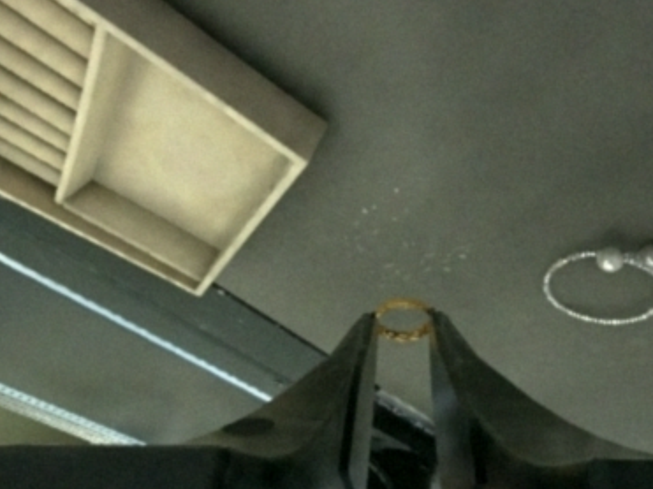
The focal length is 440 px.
The photo places the silver bracelet at (611, 262) at a depth of 0.171m.
The camera is separated from the spot at pixel (446, 30) by 0.145m.
The camera depth at the spot at pixel (328, 277) is 0.267m.
Taking depth into account, the spot at pixel (495, 157) and the silver bracelet at (611, 262) are 0.069m apart.
The depth of the spot at pixel (451, 62) is 0.152m.
The camera is separated from the spot at pixel (73, 150) by 0.215m.
